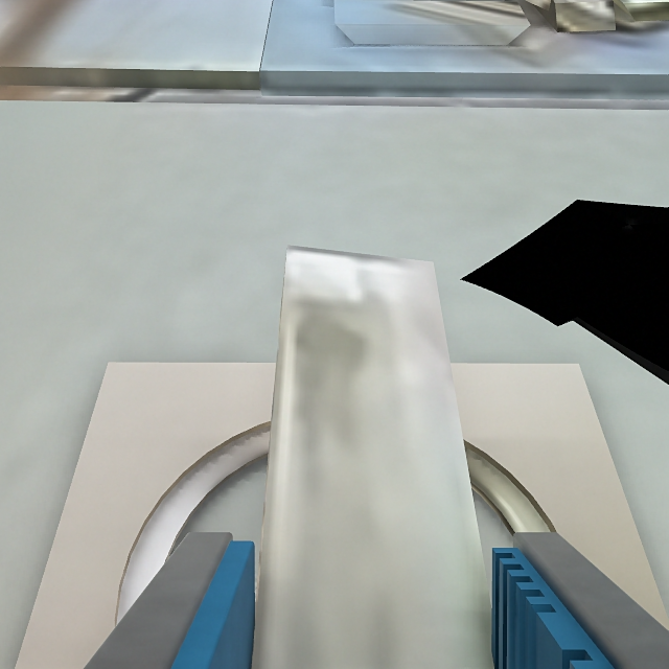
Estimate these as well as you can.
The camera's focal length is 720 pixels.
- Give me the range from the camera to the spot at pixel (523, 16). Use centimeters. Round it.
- 35 cm.
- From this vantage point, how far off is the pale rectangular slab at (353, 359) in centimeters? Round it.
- 13 cm.
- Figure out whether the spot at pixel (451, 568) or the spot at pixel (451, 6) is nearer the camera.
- The spot at pixel (451, 568).
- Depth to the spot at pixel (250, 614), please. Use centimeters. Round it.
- 9 cm.
